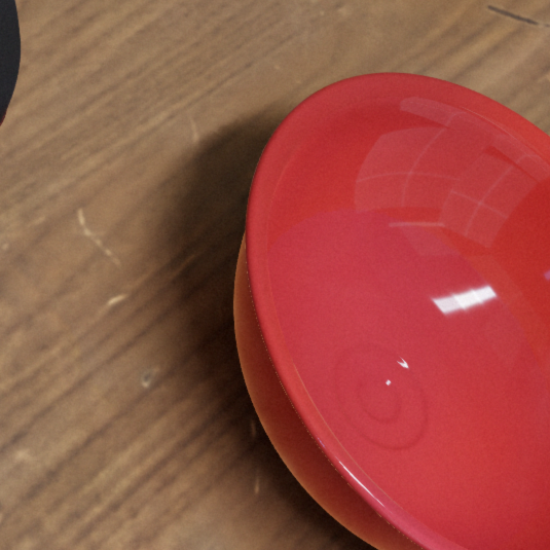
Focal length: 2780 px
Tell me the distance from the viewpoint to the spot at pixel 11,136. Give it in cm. 78.1 centimeters.
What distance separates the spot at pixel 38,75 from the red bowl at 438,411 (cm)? 15.4 centimeters.
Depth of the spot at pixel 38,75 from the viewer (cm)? 79.8 centimeters.
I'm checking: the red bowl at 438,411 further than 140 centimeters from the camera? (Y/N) N.
